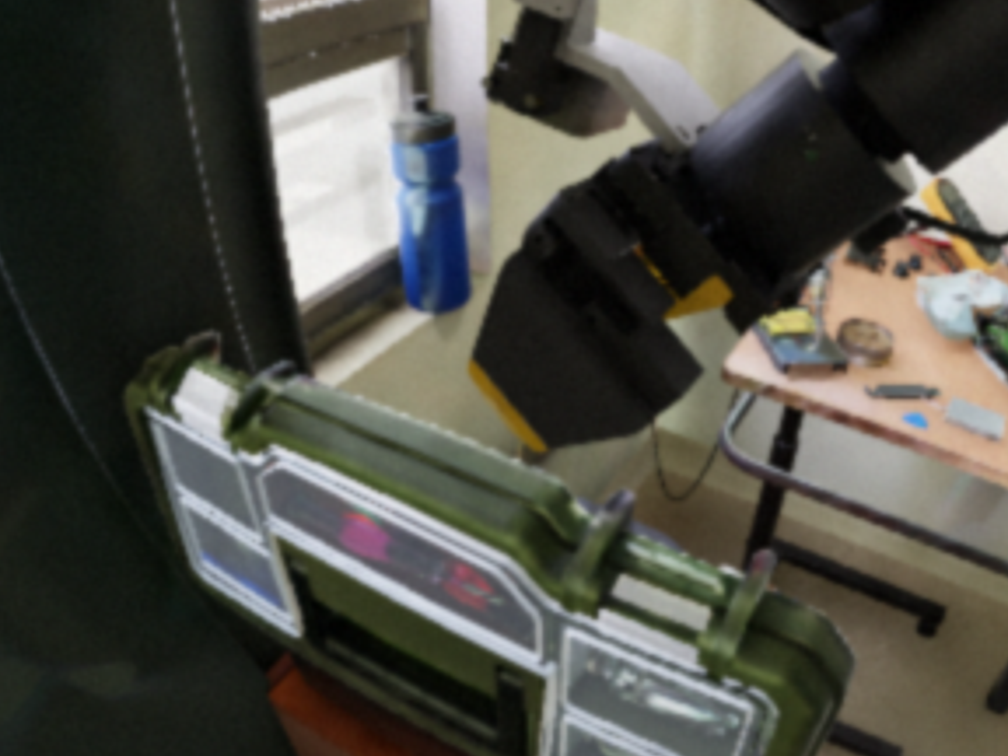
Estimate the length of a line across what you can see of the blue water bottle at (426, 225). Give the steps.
Real size ≈ 7.2 cm
Edge pixels: (395, 228), (464, 222)
Apparent size = √((464 − 395)² + (228 − 222)²) = 69 px
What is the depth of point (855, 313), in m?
0.890
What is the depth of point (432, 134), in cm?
72.0
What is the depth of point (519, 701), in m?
0.378
